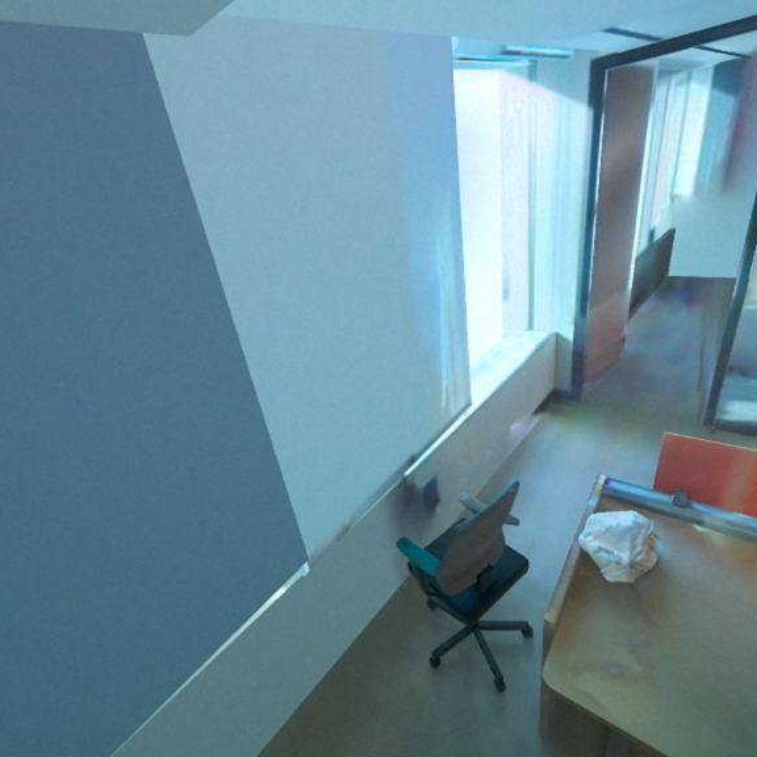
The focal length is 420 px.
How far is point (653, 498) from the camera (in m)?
1.797
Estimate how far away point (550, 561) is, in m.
2.491
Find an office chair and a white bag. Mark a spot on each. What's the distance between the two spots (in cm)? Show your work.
Office chair: pixel (476, 561), depth ≈ 174.4 cm
White bag: pixel (617, 547), depth ≈ 155.6 cm
Gap across the image ≈ 48.9 cm
Depth gap = 174.4 − 155.6 = 18.8 cm
Distance = √(gap across the image² + depth gap²) = √(48.9² + 18.8²) = 52.4 cm
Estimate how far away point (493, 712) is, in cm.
187.8
